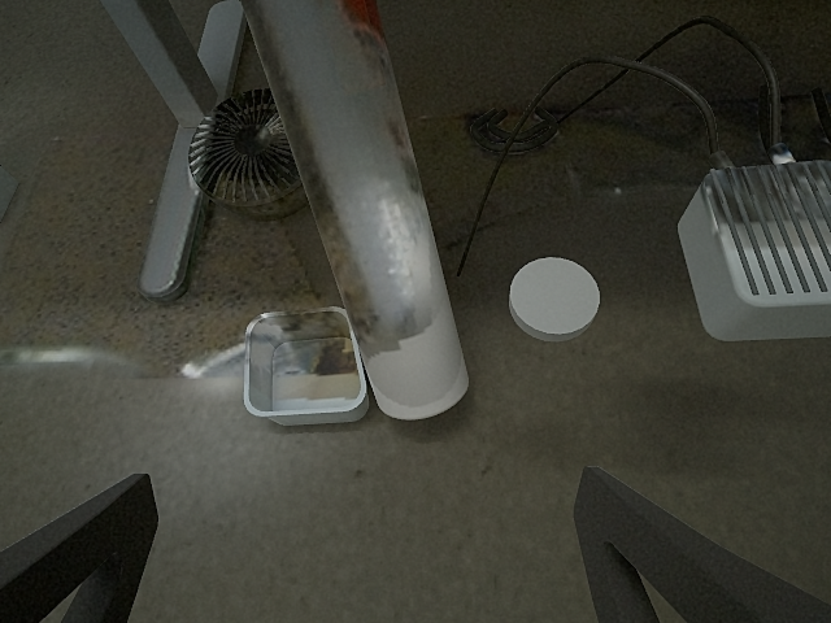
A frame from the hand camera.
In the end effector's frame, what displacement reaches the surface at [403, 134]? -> 0.016 metres to the right, then 0.025 metres up, then 0.397 metres forward
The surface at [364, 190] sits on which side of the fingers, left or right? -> left
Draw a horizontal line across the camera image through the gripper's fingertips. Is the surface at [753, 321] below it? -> no
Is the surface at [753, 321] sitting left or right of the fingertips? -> right
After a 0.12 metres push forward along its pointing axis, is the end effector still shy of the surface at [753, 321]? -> yes
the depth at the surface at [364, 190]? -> 0.446 metres
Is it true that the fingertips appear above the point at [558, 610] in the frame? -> yes
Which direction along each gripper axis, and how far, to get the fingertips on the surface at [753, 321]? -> 0.207 metres to the right, then 0.049 metres down, then 0.170 metres forward
